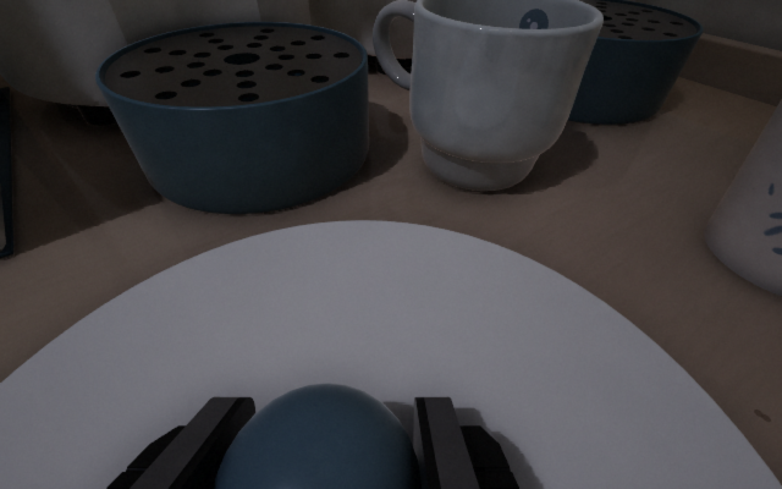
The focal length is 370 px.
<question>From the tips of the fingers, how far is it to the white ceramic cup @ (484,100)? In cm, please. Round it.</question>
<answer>Approx. 13 cm</answer>
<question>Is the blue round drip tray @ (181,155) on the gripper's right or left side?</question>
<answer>Left</answer>
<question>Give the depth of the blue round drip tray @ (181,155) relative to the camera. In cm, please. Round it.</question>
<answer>Approx. 15 cm</answer>
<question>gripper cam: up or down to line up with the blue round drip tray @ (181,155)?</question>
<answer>Up</answer>
